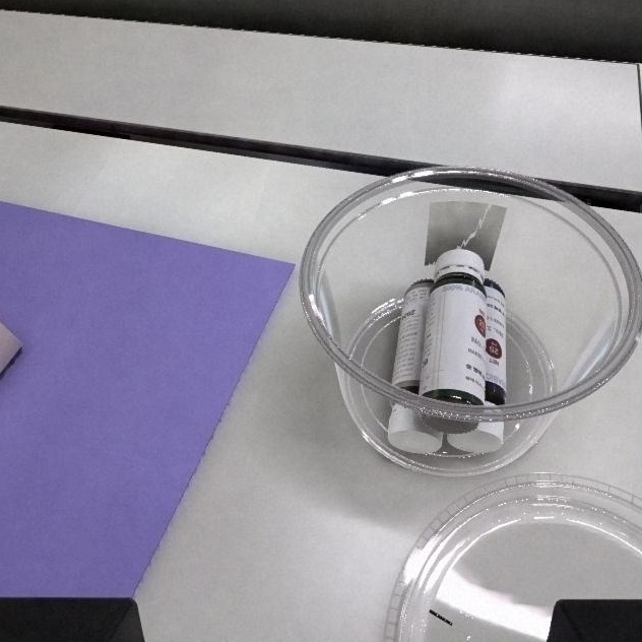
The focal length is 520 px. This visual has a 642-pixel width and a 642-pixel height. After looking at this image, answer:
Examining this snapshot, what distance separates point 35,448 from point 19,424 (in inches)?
0.65

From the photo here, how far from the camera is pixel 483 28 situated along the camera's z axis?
426 mm

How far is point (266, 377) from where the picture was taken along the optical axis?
245mm

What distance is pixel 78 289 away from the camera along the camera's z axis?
0.941ft

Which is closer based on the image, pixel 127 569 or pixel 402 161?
pixel 127 569

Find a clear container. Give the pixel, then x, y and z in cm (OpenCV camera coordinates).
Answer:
(580, 278), at (10.3, -1.7, 20.1)

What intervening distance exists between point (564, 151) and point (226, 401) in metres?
0.261

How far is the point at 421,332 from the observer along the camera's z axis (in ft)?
0.728

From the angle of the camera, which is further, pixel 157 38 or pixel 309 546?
pixel 157 38

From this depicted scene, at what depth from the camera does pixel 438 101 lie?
0.371 meters

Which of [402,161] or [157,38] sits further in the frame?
[157,38]

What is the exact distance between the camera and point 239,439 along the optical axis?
22.8cm

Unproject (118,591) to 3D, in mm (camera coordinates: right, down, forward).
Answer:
(-73, 98, 194)

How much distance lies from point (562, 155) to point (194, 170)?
238 millimetres

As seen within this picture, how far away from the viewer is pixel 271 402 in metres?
0.237

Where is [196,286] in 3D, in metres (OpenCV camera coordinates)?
(-0.066, -0.018, 0.280)

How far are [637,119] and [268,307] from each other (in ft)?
0.924

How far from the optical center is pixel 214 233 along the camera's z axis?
0.308 meters
